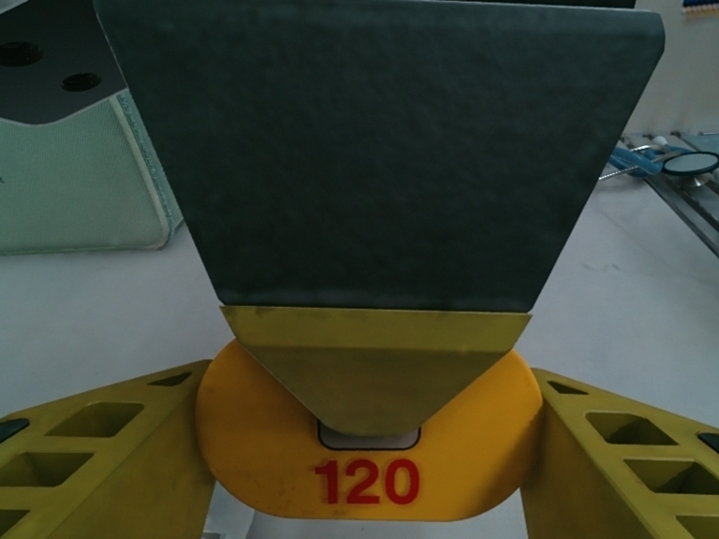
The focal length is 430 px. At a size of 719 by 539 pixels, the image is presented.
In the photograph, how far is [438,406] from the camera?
0.210 feet

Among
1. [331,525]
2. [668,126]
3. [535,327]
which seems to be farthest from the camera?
[668,126]

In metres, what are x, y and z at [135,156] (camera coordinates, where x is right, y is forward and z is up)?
(-0.173, 0.348, 0.088)

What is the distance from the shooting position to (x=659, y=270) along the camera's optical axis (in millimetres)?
283

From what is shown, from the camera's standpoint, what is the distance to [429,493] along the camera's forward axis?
0.261 feet

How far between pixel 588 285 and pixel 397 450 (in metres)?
0.251

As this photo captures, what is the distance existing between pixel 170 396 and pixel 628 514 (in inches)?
2.77

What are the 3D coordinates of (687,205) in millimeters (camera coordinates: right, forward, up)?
(276, 346, 54)

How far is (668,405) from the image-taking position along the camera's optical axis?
203mm

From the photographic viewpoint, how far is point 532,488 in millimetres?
81

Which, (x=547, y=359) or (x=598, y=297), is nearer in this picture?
(x=547, y=359)

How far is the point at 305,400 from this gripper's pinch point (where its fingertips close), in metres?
0.038

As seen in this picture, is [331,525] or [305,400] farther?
[331,525]

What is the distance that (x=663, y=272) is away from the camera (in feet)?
0.922

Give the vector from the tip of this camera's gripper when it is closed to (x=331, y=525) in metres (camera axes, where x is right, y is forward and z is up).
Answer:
(-0.015, 0.084, -0.083)

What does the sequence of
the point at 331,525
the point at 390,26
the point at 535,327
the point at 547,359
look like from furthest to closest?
the point at 535,327 → the point at 547,359 → the point at 331,525 → the point at 390,26

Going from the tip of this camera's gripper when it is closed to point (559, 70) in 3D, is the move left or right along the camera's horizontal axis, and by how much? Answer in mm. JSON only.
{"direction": "right", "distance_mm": 18}

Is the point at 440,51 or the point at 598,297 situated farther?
the point at 598,297

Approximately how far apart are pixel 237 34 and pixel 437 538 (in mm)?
189

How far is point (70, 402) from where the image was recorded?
7.5 cm

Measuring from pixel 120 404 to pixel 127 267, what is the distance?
34.2cm

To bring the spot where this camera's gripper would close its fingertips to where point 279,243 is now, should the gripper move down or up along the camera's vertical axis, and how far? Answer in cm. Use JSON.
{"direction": "up", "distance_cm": 2.8}

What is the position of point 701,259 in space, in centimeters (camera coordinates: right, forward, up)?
(23.8, 28.6, 0.7)

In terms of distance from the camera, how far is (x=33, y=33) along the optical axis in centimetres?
8.3

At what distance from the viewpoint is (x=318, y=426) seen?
7.9cm

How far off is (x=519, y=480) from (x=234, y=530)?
0.393 feet

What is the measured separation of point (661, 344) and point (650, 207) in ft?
0.546
